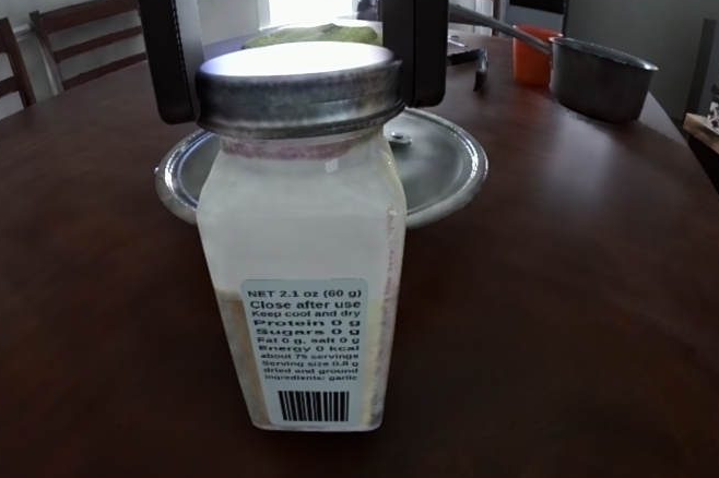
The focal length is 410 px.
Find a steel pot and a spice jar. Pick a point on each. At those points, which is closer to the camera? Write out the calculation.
Steel pot: pixel (579, 66), depth: about 38.1 cm
Spice jar: pixel (285, 285), depth: about 8.5 cm
Compare the depths: 8.5 < 38.1
Closer: spice jar
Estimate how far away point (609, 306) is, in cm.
17.0
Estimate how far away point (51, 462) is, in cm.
11.7
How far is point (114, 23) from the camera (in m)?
1.161
